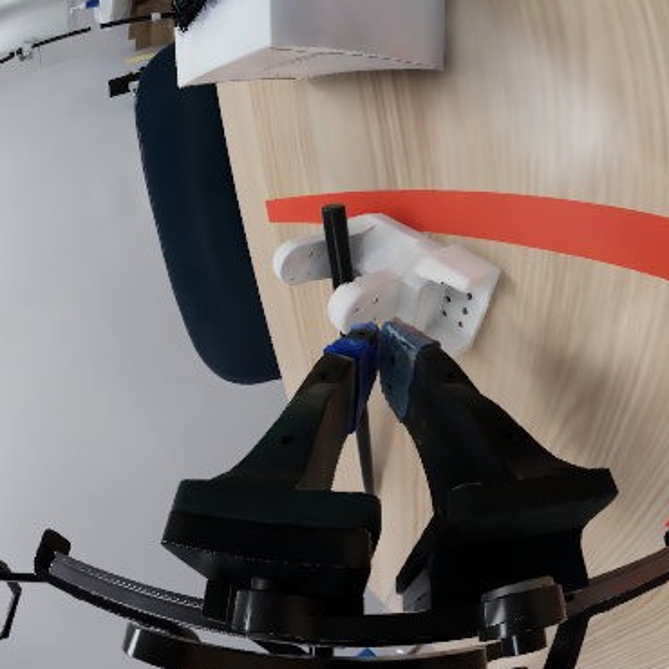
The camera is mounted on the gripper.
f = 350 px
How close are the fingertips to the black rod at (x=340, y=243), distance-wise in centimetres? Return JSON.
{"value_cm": 5.2}

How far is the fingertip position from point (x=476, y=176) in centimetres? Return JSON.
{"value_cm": 7.4}

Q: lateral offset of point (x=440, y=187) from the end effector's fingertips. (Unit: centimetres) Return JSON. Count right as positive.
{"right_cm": 2.9}

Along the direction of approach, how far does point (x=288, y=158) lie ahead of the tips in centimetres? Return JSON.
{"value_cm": 15.2}

